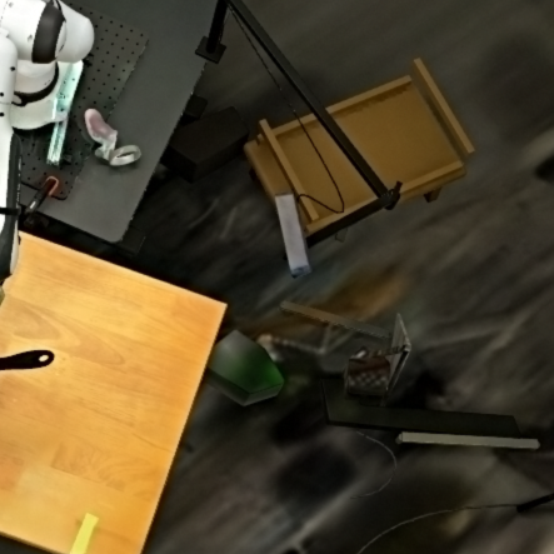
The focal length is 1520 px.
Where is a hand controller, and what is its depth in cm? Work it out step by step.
Location: (104, 131)
Edges: (86, 123), (129, 162)
Span in the image = sqrt((129 - 86)^2 + (162 - 123)^2) = 58 px
Physical span ≈ 12.7 cm
Depth = focal length * physical span / span in the image = 1520 * 12.7 / 58 = 332.8 cm
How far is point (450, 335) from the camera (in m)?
4.071
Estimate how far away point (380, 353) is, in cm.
375.2
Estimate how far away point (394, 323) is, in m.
4.061
